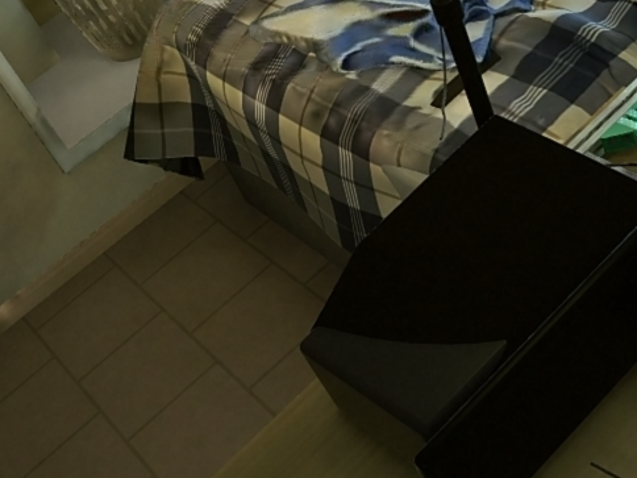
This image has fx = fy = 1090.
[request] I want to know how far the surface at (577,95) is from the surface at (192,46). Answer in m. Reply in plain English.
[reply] roughly 1.03 metres
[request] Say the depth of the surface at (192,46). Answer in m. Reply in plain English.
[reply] Depth: 2.64 metres.
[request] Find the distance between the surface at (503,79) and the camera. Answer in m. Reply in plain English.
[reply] The surface at (503,79) sits about 2.10 metres away.
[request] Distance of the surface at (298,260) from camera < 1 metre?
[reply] no
